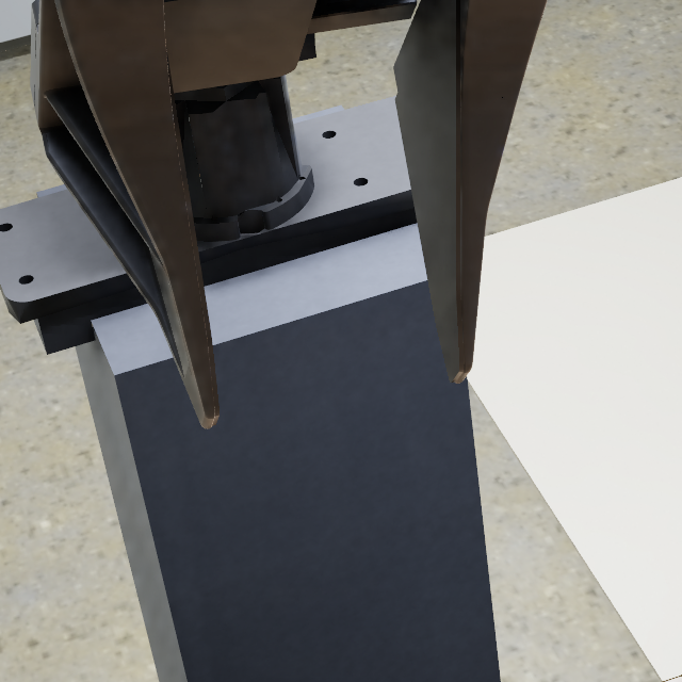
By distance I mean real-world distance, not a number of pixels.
1. what is distance between the spot at (512,512) and the spot at (45,561)
Between the spot at (512,512) and the spot at (45,561), the distance is 0.44 metres.
2. please estimate depth for the spot at (678,445)
The spot at (678,445) sits 2.05 metres from the camera.
3. Compare the depth of the spot at (45,561) and the spot at (353,504). Which is farther?
Of the spot at (45,561) and the spot at (353,504), the more distant from the viewpoint is the spot at (45,561).
4. Find the distance between the spot at (562,314) and the camera.
The camera is separated from the spot at (562,314) by 2.23 metres.
5. What's the distance between the spot at (497,355) and the spot at (562,314)?
The Euclidean distance from the spot at (497,355) to the spot at (562,314) measures 0.09 metres.
6. Give the depth of the spot at (497,355) relative to the camera.
Relative to the camera, the spot at (497,355) sits at a depth of 2.19 metres.
7. camera-to-spot at (512,512) minus camera-to-spot at (199,550)?
The depth gap between the spot at (199,550) and the farther spot at (512,512) is 1.12 metres.
